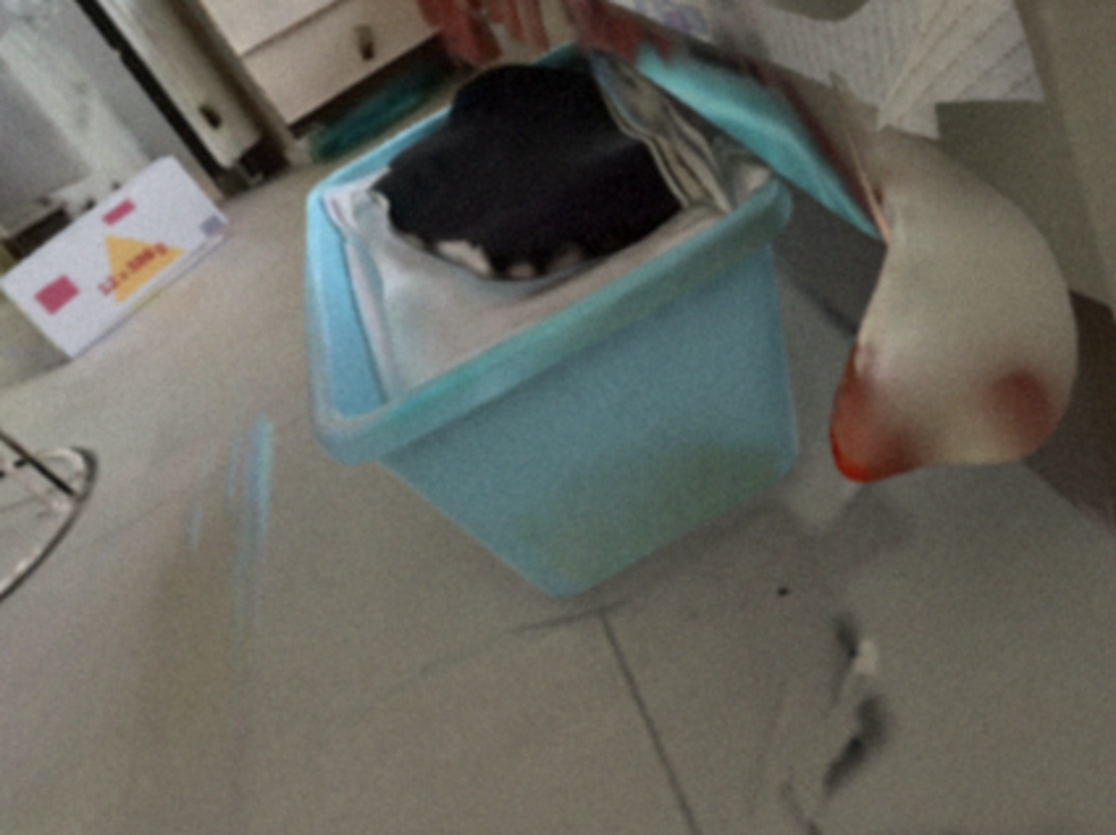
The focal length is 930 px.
1. Please check if the printed white carton at (114, 245)'s width goes beyond 8 cm. Write 1 for yes and 0 for no.
1
2. What size is the printed white carton at (114, 245) along its longest edge (centimetres)?
36.1
3. How far into the scene is the printed white carton at (114, 245), counting from the camera (centimetres)?
162.7
